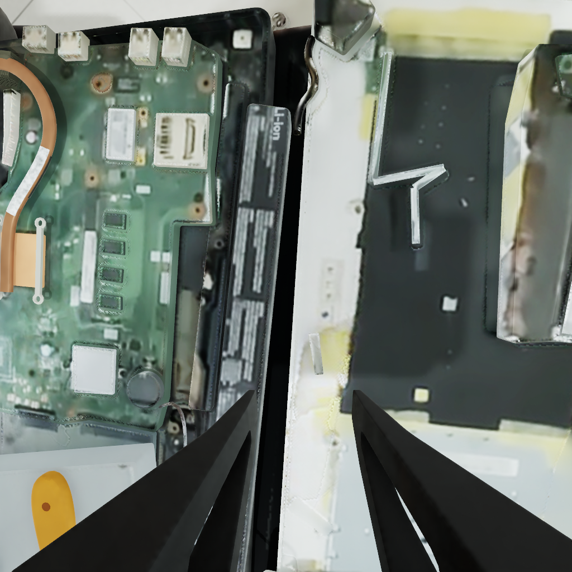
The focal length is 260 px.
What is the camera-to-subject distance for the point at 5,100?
14.1 cm

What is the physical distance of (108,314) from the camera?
5.64 inches

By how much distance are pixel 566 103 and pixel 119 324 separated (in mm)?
245

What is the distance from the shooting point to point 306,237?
139 mm

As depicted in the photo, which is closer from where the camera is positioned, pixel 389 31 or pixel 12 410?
pixel 389 31

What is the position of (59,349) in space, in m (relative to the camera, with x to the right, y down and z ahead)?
(-0.128, 0.036, 0.148)

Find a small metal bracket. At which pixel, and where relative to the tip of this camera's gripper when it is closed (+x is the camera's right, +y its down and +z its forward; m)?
[315,339], offset (0.008, -0.020, 0.029)

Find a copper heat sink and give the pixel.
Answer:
(28, 254)

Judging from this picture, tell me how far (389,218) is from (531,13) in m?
0.120

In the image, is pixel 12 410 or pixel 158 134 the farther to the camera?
pixel 12 410

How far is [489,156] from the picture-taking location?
0.133 meters

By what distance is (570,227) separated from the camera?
12.3cm

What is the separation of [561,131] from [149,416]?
0.248 m

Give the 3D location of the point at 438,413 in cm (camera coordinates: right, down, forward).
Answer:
(8.1, 6.8, 13.9)

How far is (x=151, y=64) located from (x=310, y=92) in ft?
0.272

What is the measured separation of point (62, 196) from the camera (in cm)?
14.4

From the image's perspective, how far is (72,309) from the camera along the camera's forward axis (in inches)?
5.74

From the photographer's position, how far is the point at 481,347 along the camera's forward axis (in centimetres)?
13.7

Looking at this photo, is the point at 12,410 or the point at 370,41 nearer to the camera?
the point at 370,41
